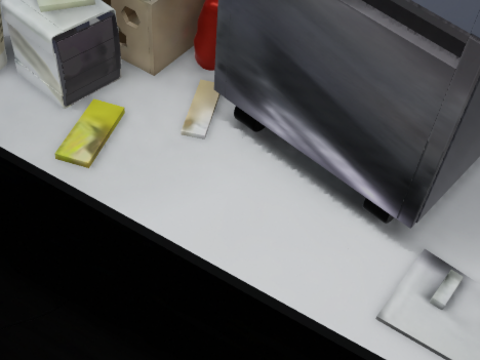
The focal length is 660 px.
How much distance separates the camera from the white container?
1000 millimeters

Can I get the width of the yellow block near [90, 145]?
55 millimeters

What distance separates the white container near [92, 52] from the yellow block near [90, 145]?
142 millimeters

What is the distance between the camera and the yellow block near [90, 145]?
978 millimeters

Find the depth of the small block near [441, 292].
891 millimeters

